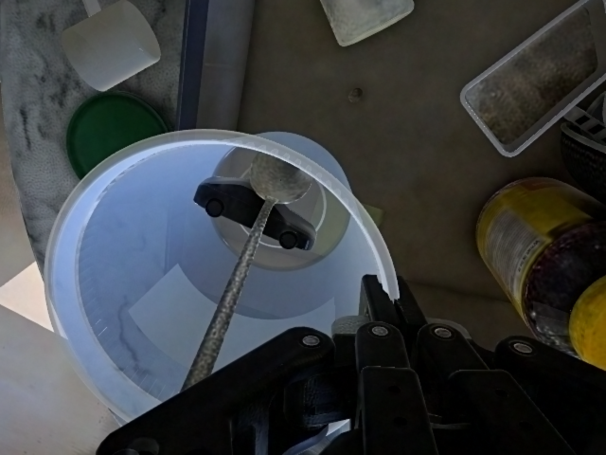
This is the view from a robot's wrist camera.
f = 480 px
Which is nearer to the camera, would you say: the clear plastic tray at (506, 114) or the teaspoon at (293, 182)?
The teaspoon.
how far away is the spot at pixel (258, 237) from the camera in this shot
No need to be exact.
Around 22 centimetres.
Given the white plastic scoop at (131, 39) and the spot at pixel (413, 204), return the one farther from the camera.
The spot at pixel (413, 204).
